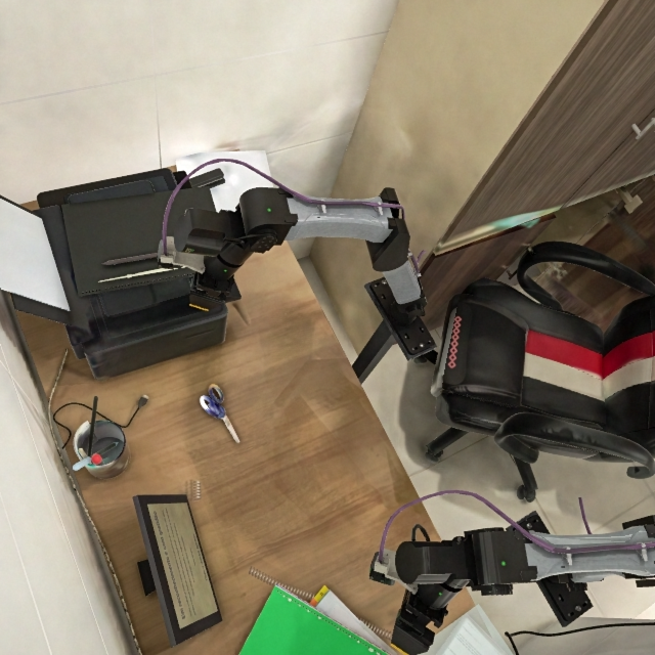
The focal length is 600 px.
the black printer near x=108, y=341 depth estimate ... 1.10 metres.
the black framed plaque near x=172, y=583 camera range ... 0.96 metres.
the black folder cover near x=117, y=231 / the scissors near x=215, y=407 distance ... 0.40 metres.
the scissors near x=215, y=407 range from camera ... 1.22 metres.
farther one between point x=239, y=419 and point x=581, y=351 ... Point x=581, y=351.
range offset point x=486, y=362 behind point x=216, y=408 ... 0.58 metres.
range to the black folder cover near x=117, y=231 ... 1.19 metres.
